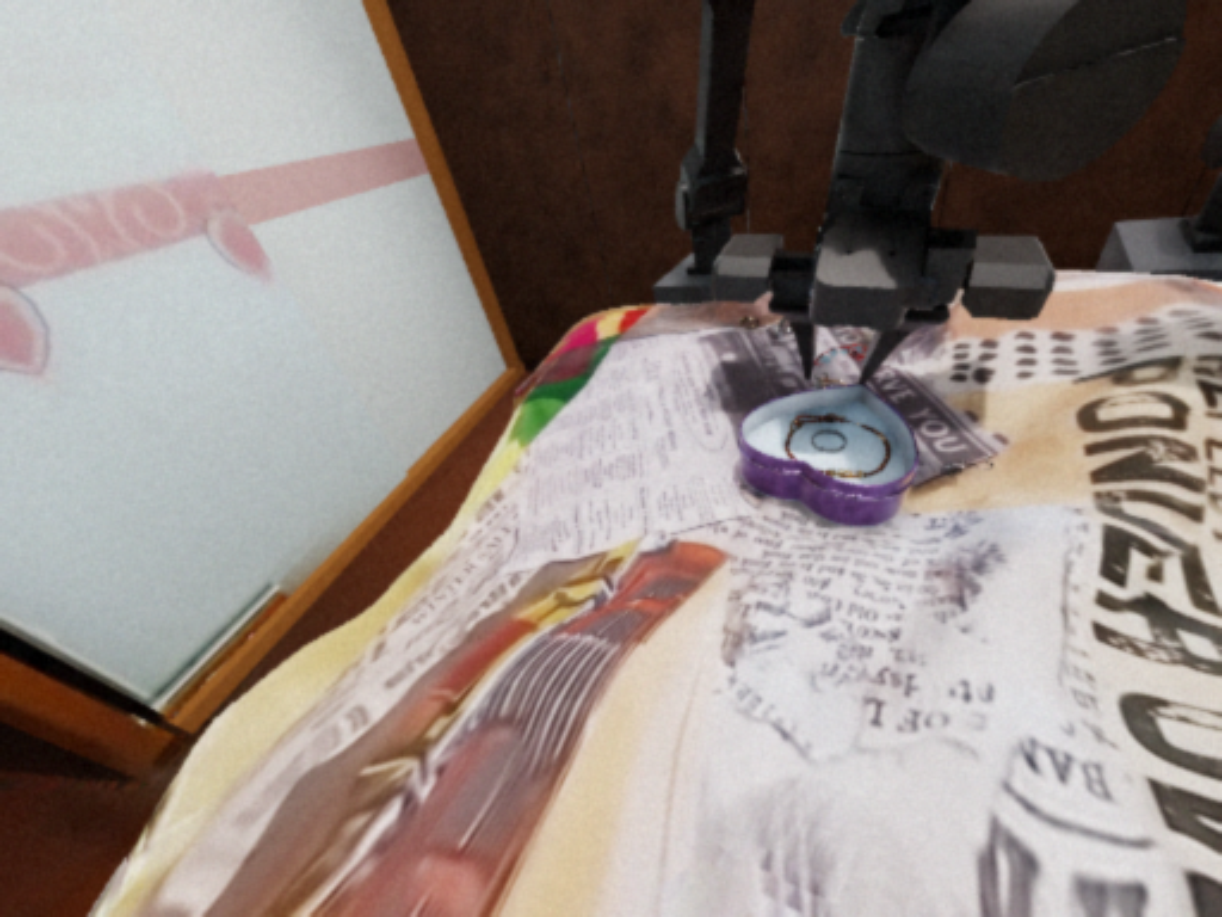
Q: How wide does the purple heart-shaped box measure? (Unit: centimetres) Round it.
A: 11 cm
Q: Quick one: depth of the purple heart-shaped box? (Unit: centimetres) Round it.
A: 28 cm
